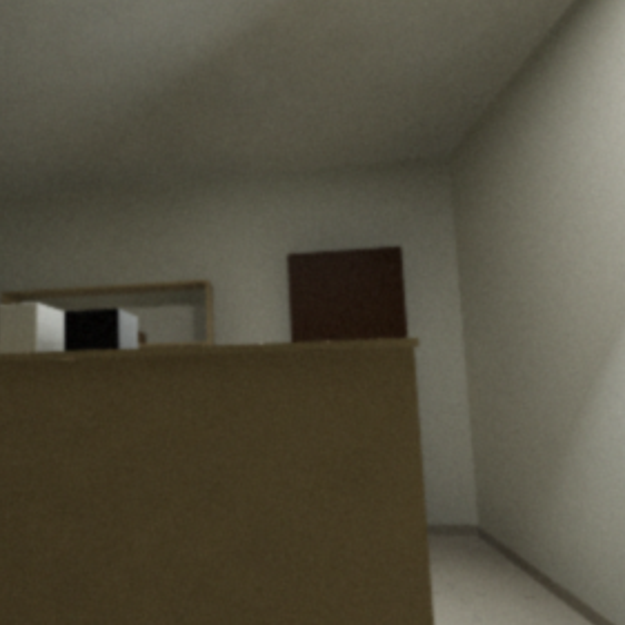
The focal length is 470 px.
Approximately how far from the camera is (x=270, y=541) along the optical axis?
110.9 centimetres

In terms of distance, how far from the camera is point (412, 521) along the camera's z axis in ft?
3.806

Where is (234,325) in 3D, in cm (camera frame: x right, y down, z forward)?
(-73.3, 12.8, 355.5)

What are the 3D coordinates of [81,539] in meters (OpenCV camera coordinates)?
(-0.620, 0.591, 1.042)

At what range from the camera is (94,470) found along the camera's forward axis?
3.511ft

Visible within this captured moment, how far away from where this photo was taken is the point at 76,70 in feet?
7.174

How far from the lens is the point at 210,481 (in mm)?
1108

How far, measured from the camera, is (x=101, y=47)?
2085 millimetres

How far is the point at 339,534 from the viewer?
44.61 inches

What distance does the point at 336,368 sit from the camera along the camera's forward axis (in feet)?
3.895

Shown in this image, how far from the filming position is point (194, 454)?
111.1 centimetres

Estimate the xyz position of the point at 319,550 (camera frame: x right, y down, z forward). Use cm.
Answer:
(-2.9, 57.3, 112.2)
